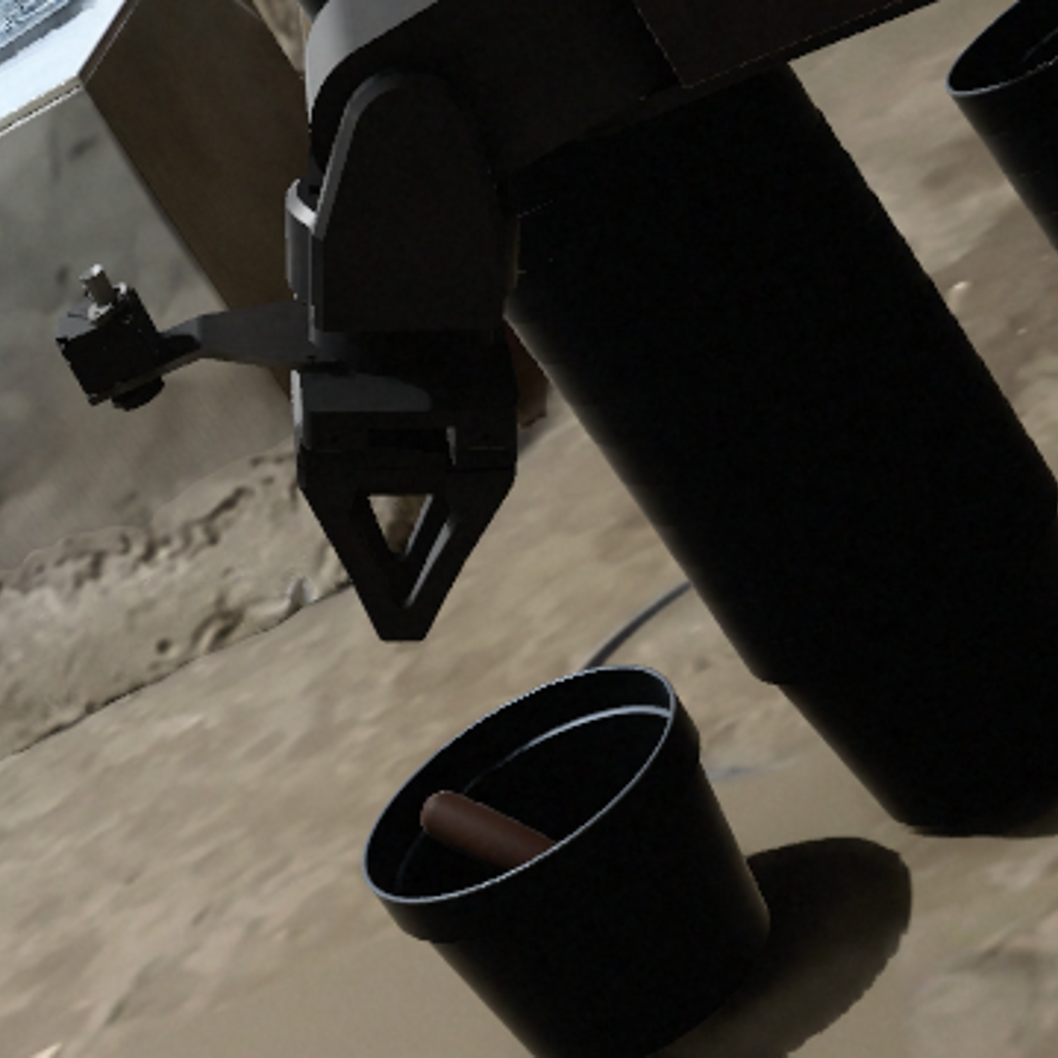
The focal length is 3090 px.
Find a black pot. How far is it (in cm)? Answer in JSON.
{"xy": [633, 921], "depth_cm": 116.6}
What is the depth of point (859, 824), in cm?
125.4
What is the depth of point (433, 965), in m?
1.353
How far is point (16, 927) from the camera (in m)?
1.648
